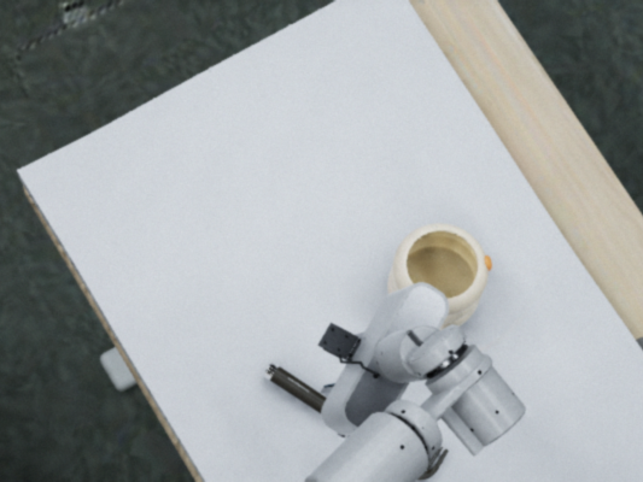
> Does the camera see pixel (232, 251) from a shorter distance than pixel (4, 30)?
yes
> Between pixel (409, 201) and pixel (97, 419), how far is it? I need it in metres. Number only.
0.74
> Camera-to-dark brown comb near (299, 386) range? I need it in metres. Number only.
2.47
